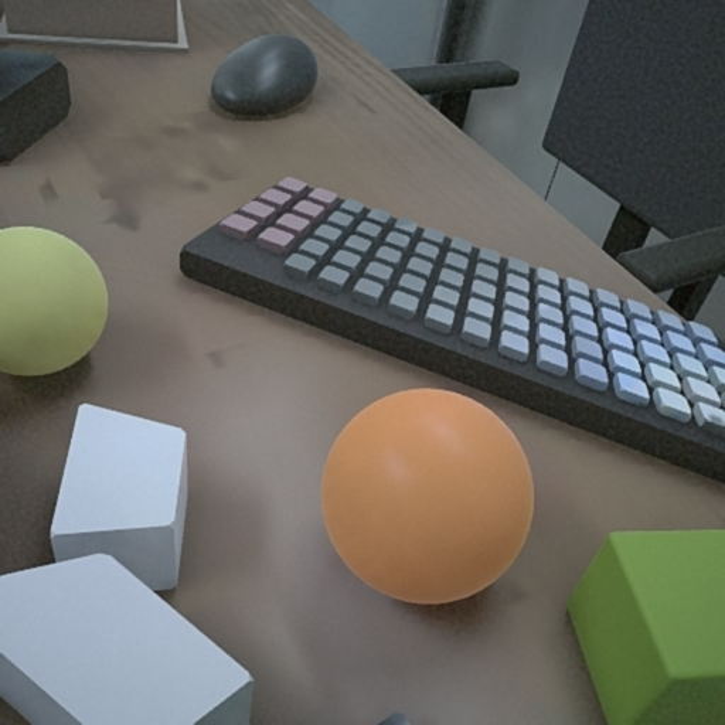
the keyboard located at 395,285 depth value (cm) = 40.6
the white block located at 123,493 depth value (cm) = 25.5
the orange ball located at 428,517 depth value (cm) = 23.7
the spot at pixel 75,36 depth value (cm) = 62.3
